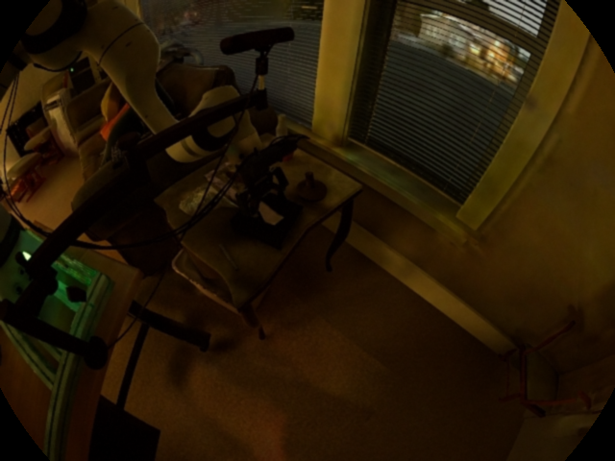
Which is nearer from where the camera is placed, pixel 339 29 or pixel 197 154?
pixel 197 154

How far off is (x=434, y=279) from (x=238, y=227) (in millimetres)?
974

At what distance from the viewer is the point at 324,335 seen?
1046mm

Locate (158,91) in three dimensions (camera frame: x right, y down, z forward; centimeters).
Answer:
(-64.8, -60.2, 76.6)

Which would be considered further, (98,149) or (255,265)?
(98,149)

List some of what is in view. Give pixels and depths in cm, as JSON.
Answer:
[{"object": "brown stand", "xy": [312, 185], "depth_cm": 73.4}]

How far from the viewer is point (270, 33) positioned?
28.0 centimetres

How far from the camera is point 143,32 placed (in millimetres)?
229

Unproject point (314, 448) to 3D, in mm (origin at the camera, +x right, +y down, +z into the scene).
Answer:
(31, 934, 713)

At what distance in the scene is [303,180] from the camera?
0.794m

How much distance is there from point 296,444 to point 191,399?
50.3 centimetres

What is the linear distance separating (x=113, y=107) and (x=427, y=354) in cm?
267.2

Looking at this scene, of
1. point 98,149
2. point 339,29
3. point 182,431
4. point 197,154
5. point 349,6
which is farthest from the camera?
point 98,149

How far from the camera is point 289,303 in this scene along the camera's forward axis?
3.715 ft

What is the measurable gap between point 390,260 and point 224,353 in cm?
95.5

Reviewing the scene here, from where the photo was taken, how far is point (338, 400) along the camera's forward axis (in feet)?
2.824

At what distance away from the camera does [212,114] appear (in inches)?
12.04

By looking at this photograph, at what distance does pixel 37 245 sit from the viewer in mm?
296
